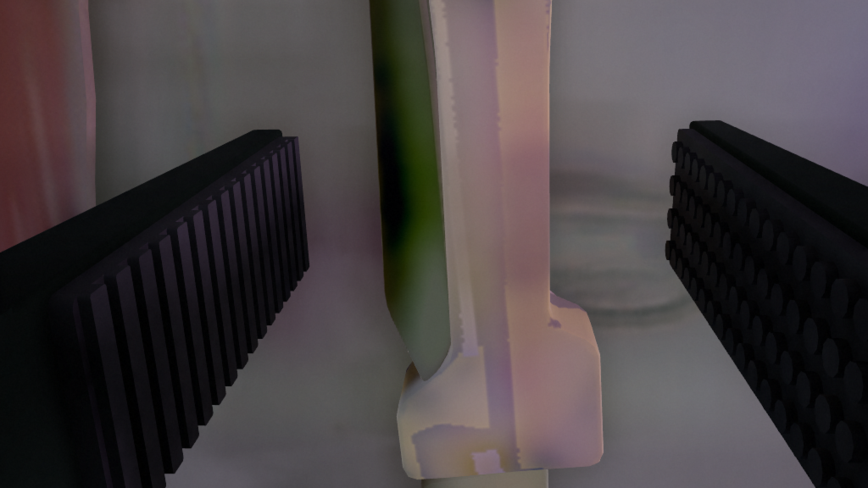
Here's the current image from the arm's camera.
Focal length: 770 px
the surface at column 308, row 319 vs the surface at column 20, row 107 closer to fingers: surface at column 308, row 319
the surface at column 575, row 98 side-to-side offset from the fingertips (m; count left as positive): -0.016
TCP to the surface at column 575, row 98 along tool axis (m): 0.014
